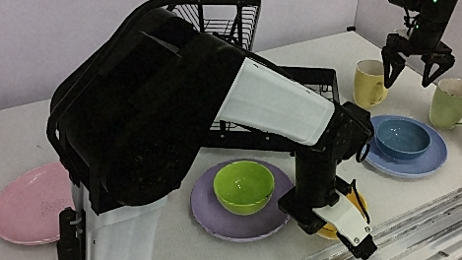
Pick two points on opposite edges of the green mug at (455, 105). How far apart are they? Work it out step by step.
Physical span ≈ 11.4 cm
Opposite edges: (455, 78), (455, 125)
Span in pixels = 125 − 78 = 47 px
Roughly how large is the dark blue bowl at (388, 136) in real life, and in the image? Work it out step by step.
Physical span ≈ 12.0 cm
Opposite edges: (375, 139), (431, 139)
Span in pixels = 431 − 375 = 56 px
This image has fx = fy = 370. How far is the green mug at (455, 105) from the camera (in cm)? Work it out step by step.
Distance = focal length × physical span / span in pixels = 370 × 11.4 / 47 = 89.7 cm
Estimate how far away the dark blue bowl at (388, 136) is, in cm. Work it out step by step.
Distance = focal length × physical span / span in pixels = 370 × 12.0 / 56 = 79.3 cm
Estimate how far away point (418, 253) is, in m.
0.624
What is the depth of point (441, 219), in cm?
67.9
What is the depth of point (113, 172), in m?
0.220
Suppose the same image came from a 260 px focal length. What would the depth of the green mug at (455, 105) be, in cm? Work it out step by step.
Distance = focal length × physical span / span in pixels = 260 × 11.4 / 47 = 63.1 cm
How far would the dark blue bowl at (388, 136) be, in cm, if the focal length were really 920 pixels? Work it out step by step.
Distance = focal length × physical span / span in pixels = 920 × 12.0 / 56 = 197.1 cm
